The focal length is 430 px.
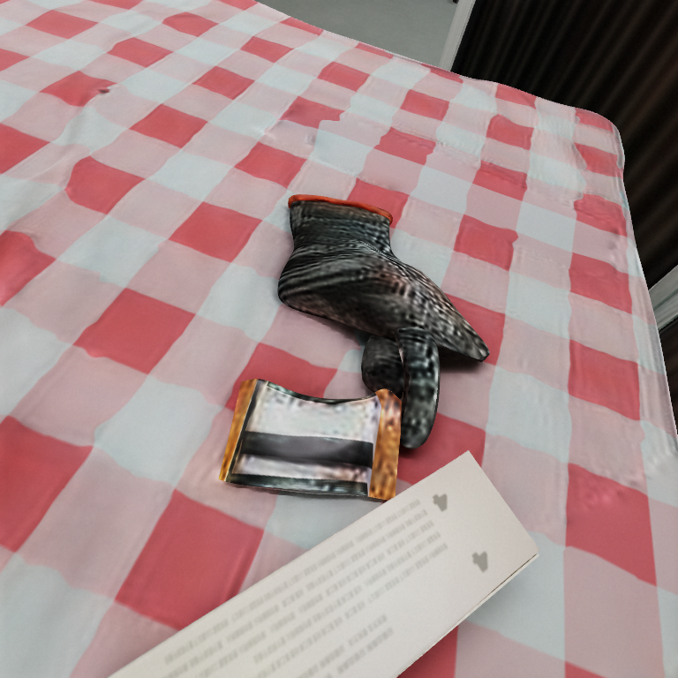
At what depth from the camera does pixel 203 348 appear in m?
0.213

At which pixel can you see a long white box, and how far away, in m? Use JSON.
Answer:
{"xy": [340, 621], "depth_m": 0.121}

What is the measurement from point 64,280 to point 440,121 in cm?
32.3

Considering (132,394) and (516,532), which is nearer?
(516,532)

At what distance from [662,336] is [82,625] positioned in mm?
563

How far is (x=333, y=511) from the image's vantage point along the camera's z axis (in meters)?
0.177

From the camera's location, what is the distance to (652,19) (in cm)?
43.0

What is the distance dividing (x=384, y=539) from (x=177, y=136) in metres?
0.299

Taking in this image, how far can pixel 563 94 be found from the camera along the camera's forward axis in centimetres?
53.5

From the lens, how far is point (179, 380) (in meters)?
0.201

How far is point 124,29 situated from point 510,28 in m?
0.495

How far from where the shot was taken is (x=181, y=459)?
17.8 cm

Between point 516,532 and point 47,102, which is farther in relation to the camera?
point 47,102

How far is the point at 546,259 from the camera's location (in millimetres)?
292

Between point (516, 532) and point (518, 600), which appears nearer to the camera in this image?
point (516, 532)

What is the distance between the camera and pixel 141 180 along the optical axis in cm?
27.3

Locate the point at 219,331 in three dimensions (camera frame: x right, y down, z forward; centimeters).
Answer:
(-6.1, -0.4, 21.9)

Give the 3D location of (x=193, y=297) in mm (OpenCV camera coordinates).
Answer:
(-78, -22, 229)
